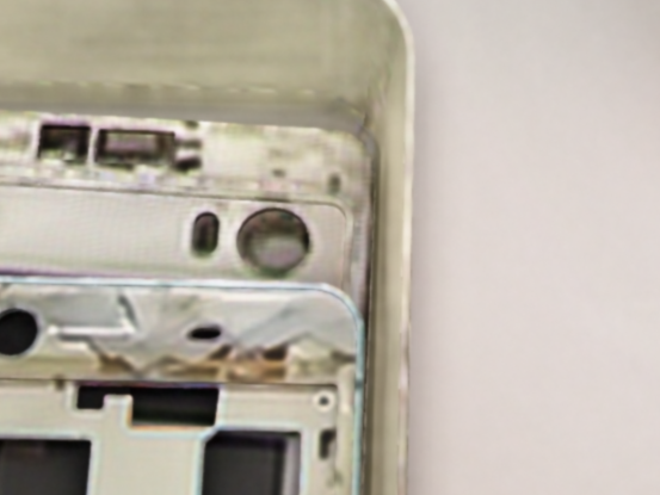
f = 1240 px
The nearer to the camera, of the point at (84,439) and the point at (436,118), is the point at (84,439).
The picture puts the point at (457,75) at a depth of 20.9 centimetres.
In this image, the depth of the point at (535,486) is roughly 18.5 centimetres.
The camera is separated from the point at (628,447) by 18.7 centimetres.
